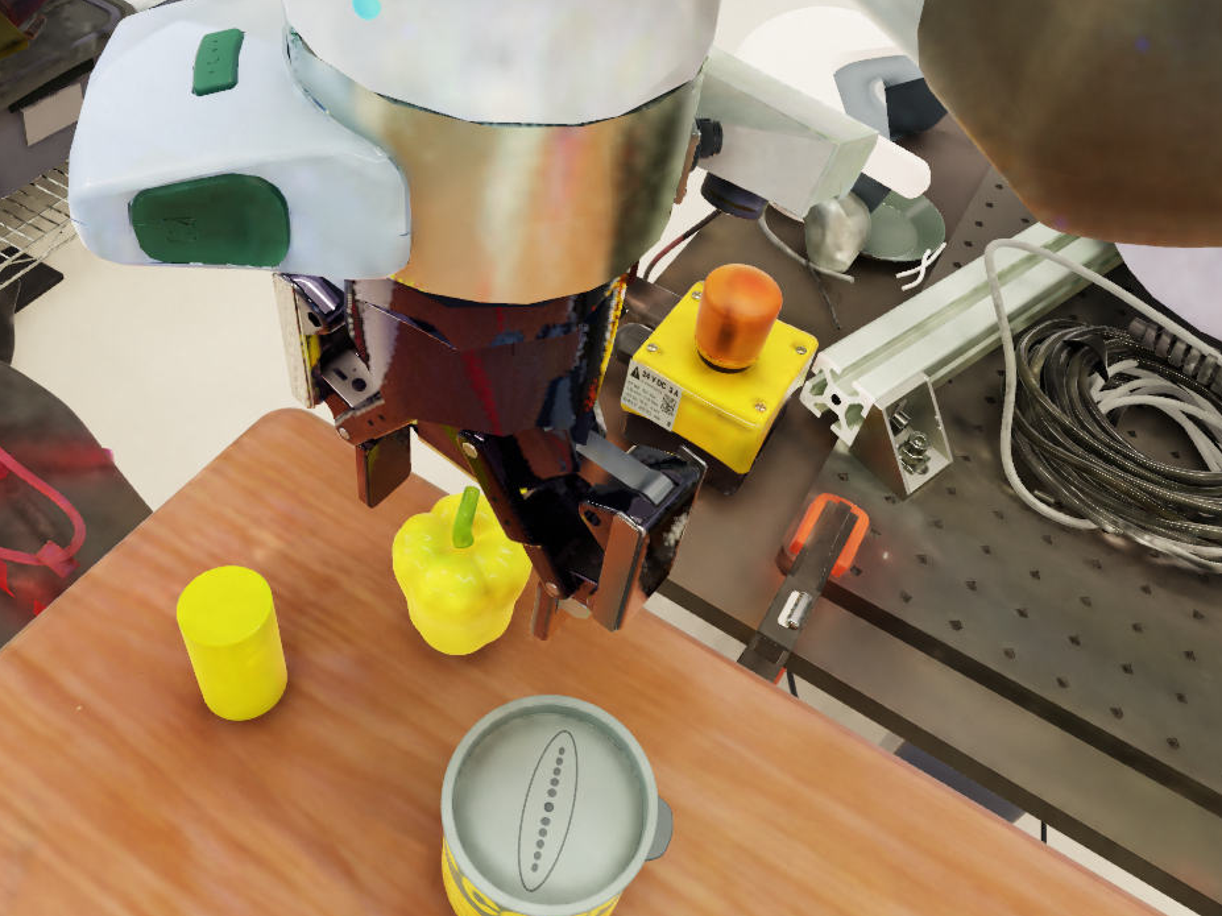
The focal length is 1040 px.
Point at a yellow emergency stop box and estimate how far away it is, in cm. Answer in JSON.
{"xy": [721, 392], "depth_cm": 49.5}
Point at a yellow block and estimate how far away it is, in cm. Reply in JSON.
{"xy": [220, 646], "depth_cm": 32.9}
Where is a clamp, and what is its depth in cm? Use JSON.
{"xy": [798, 593], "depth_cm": 44.2}
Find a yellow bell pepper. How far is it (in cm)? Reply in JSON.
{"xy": [462, 581], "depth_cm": 35.8}
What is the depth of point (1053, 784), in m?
0.450
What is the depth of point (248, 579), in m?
0.345
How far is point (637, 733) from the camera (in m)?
0.390
